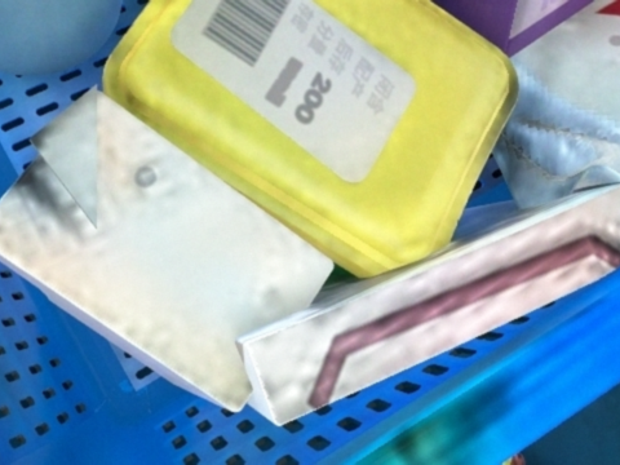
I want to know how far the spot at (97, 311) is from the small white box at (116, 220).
19 millimetres
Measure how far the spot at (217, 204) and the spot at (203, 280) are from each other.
17 millimetres
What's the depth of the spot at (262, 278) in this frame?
156 millimetres
